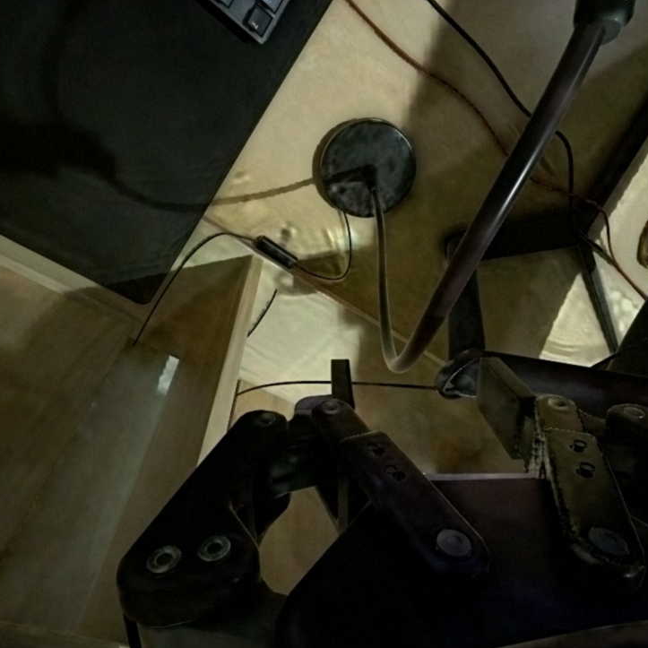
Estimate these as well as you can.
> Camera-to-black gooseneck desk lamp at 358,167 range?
In this image, the depth of the black gooseneck desk lamp at 358,167 is roughly 518 mm.
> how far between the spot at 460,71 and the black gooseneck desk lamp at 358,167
As the crow flies, the spot at 460,71 to the black gooseneck desk lamp at 358,167 is 152 mm.
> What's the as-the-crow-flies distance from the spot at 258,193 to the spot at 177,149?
From the spot at 258,193 to the spot at 177,149 it is 109 mm.
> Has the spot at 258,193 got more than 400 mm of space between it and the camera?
Yep.
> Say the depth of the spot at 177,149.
In camera coordinates, the spot at 177,149 has a depth of 514 mm.
